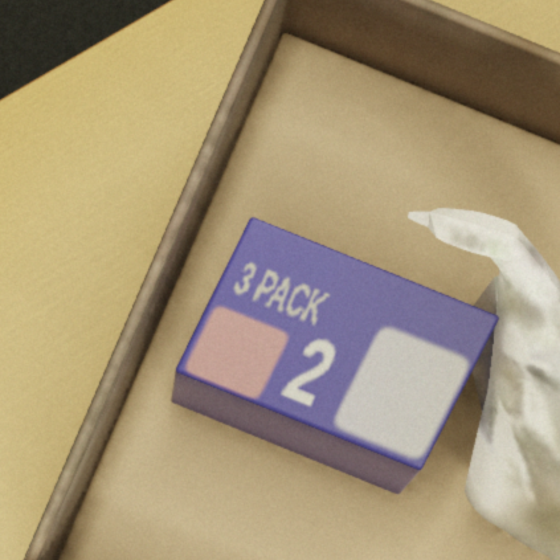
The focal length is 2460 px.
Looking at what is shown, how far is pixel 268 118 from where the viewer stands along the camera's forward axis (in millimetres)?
1415

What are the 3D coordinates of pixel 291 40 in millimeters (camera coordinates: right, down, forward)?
(7, -138, 1426)

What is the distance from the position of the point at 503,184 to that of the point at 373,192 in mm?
75

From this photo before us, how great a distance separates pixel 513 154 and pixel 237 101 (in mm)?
189

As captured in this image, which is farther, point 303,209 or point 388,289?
point 303,209

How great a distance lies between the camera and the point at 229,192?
140.4cm

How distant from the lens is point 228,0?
1587 mm

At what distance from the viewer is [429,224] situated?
1.275m

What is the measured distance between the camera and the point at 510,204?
4.639 feet

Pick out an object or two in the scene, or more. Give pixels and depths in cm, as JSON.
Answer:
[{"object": "purple box", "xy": [274, 328], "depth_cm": 127.5}, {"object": "white plastic bag", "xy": [543, 483], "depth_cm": 128.6}]

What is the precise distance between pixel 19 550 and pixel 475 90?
396mm

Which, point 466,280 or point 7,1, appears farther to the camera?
point 7,1

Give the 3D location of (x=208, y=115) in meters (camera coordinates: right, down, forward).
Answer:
(-0.045, -0.104, 1.569)

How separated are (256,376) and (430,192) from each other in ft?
0.639

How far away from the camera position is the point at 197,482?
4.484 ft

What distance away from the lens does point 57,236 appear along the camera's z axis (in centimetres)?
154.5

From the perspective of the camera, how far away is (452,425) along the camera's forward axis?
4.539ft

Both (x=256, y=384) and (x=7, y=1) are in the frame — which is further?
(x=7, y=1)
